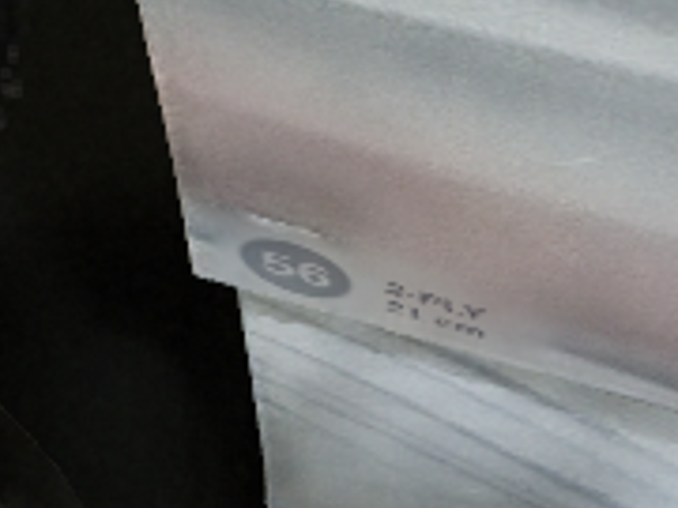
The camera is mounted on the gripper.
[request] If you measured straight from the point at (220, 193) to the point at (382, 340) with a ruler, what would you get?
[reply] Approximately 2.2 inches
[request] need distance the point at (344, 355) to the point at (645, 114)
[reply] Approximately 4.6 inches
[request] i need the depth for the point at (645, 114)
[reply] Approximately 7.3 inches
[request] Guess how far the point at (171, 246) is from the lens.
[reply] Approximately 16.4 inches
